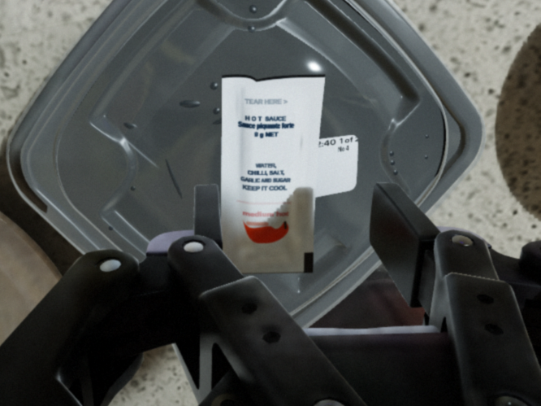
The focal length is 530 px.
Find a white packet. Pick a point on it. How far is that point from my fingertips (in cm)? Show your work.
Where the fingertips would meet: pixel (291, 210), depth ≈ 17.2 cm
White packet: pixel (250, 206), depth ≈ 21.0 cm
Forward = object depth − fingertip depth = 21.0 − 17.2 = 3.8 cm
Right of the fingertips ≈ -1.2 cm
Down from the fingertips ≈ 0.3 cm
Total distance = √(forward² + right² + down²) = √(3.8² + (-1.2)² + 0.3²) = 4.0 cm
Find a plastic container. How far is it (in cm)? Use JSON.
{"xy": [31, 120], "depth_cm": 20.7}
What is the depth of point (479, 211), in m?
0.303
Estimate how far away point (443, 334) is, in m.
0.096
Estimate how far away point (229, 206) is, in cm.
21.2
